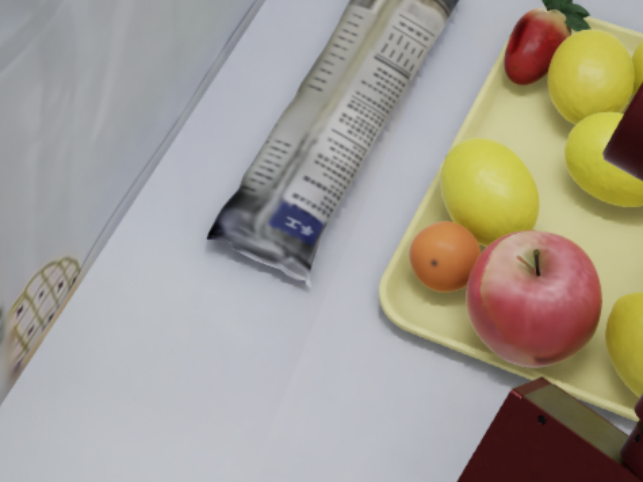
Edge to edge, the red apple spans 81 millimetres.
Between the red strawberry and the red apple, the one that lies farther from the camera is the red strawberry.
